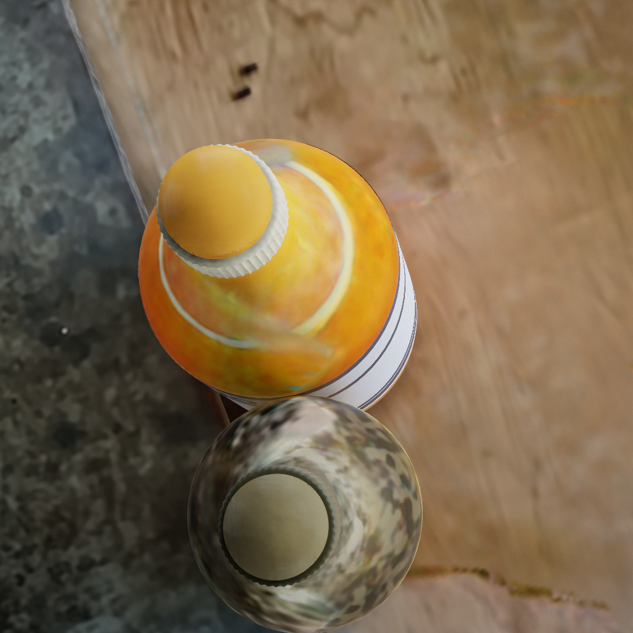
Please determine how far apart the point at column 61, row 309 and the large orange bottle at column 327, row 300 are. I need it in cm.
15.4 cm.
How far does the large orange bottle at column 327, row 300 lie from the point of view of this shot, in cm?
40.5 cm.
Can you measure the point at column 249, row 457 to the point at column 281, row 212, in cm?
7.3 cm.
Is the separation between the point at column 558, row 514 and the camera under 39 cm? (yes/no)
No.
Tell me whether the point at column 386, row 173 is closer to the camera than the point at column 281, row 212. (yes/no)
No.
